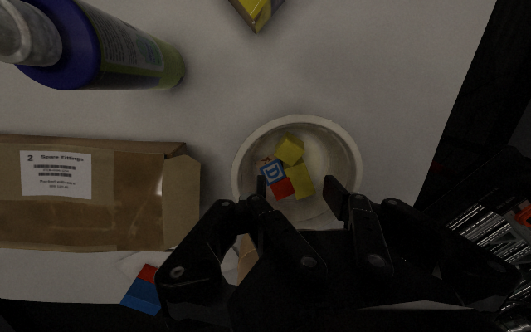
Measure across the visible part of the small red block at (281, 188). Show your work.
True size ≈ 2.8 cm
Edges: (273, 193), (291, 184)
Size in pixels = √((291 − 273)² + (193 − 184)²) = 20 px
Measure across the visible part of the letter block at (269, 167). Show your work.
True size ≈ 3.6 cm
Edges: (264, 157), (277, 180)
Size in pixels = √((277 − 264)² + (180 − 157)²) = 26 px
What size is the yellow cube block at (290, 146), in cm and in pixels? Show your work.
True size ≈ 3.6 cm
Edges: (282, 160), (297, 137)
Size in pixels = √((297 − 282)² + (160 − 137)²) = 27 px
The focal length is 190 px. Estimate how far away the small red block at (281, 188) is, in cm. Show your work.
Distance = focal length × true size / size in pixels = 190 × 2.8 / 20 = 26.6 cm
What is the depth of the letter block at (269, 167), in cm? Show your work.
Distance = focal length × true size / size in pixels = 190 × 3.6 / 26 = 26.3 cm
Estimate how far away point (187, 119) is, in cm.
25.2
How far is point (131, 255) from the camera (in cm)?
34.1
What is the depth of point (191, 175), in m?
0.230
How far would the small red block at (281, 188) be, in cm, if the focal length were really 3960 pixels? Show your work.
Distance = focal length × true size / size in pixels = 3960 × 2.8 / 20 = 554.4 cm
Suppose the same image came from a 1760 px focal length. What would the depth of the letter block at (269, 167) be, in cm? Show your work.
Distance = focal length × true size / size in pixels = 1760 × 3.6 / 26 = 243.7 cm
